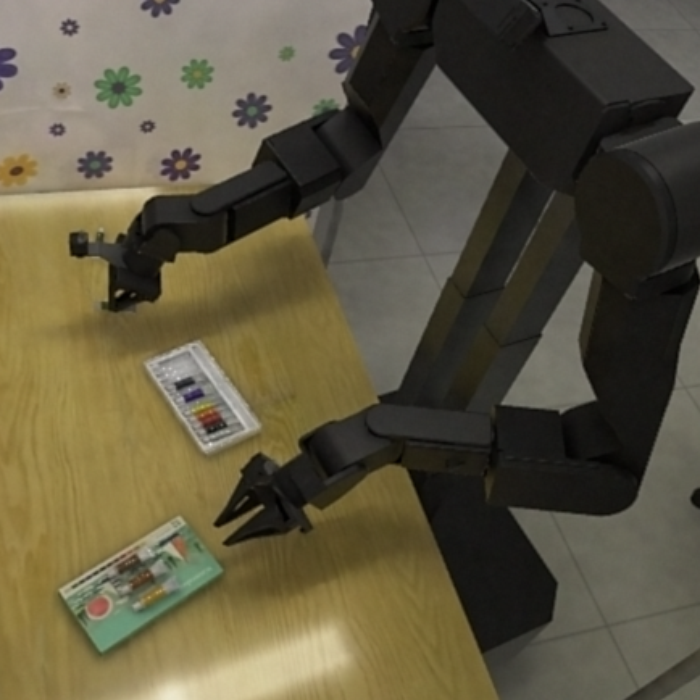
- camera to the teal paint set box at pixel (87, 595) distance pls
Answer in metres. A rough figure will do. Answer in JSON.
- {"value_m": 1.1}
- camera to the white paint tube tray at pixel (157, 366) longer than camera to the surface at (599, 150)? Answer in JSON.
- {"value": true}
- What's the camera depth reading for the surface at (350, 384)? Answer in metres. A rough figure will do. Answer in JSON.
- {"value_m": 1.4}
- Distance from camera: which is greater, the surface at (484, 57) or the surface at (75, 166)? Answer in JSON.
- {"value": "surface at (75, 166)"}
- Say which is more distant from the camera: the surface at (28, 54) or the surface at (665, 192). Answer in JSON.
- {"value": "surface at (28, 54)"}
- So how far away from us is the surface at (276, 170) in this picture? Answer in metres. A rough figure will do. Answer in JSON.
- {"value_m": 1.2}
